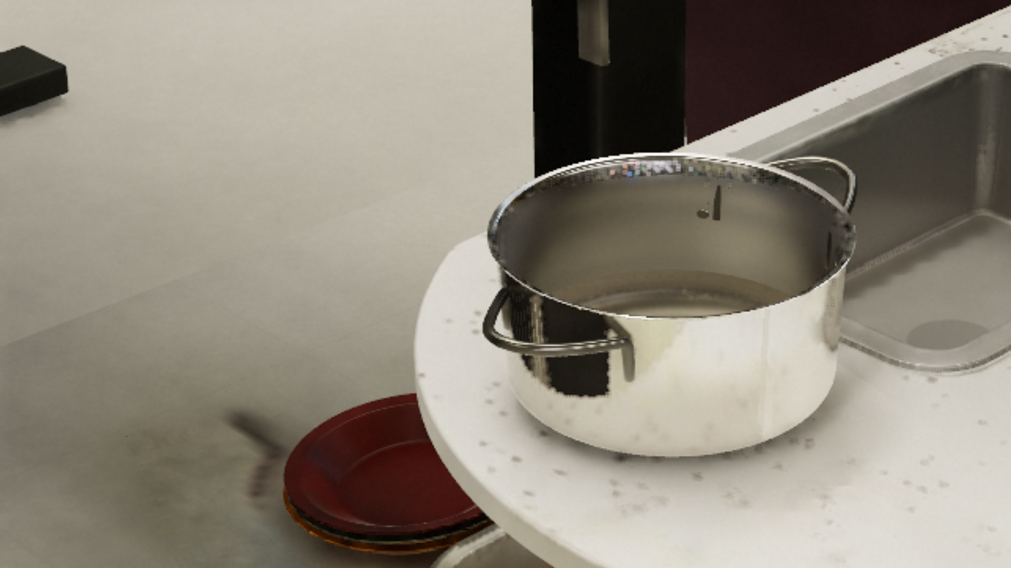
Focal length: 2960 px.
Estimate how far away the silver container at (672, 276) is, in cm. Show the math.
True size ≈ 11.9 cm
Edges: (493, 299), (840, 308)
Size in the image = sqrt((840 - 493)^2 + (308 - 299)^2) = 347 px
Depth = focal length * true size / size in the image = 2960 * 11.9 / 347 = 101.5 cm
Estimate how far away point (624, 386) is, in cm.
99.7
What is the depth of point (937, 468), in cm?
101.4
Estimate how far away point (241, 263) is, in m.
2.383
